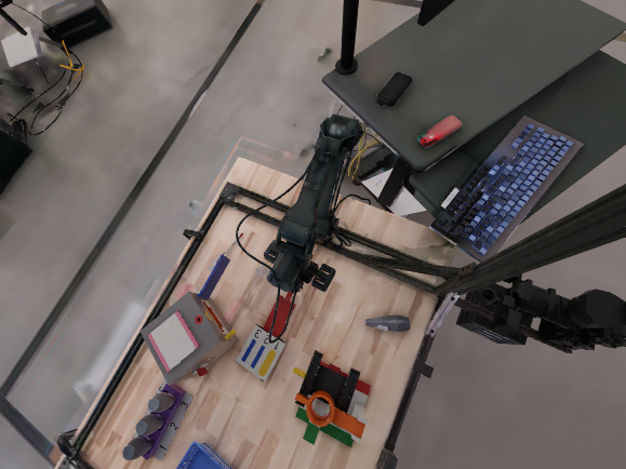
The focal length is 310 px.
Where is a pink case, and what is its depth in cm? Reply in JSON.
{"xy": [447, 128], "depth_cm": 83.8}
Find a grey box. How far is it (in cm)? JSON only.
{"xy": [174, 345], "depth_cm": 78.3}
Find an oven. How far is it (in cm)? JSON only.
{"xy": [201, 321], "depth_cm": 79.6}
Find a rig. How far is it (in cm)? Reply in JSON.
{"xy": [345, 420], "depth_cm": 65.8}
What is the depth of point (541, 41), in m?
0.899
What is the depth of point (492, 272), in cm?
53.2
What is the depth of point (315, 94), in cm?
220.7
